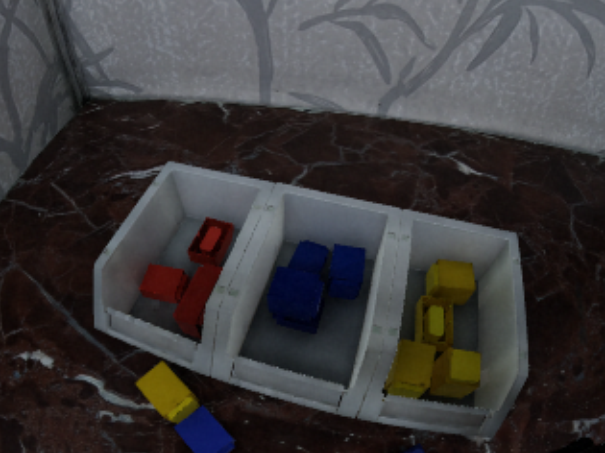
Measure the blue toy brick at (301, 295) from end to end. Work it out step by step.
Real size ≈ 4.3 cm
Edge pixels: (271, 287), (320, 300)
Size in pixels = √((320 - 271)² + (300 - 287)²) = 51 px
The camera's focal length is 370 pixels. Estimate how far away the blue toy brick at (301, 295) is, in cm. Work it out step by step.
Depth = focal length · real size / size in pixels = 370 · 4.3 / 51 = 31.2 cm
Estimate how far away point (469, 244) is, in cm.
31.6
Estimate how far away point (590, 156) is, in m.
0.500
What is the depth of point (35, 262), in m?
0.383
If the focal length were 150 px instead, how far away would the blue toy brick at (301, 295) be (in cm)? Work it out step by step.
Depth = focal length · real size / size in pixels = 150 · 4.3 / 51 = 12.6 cm
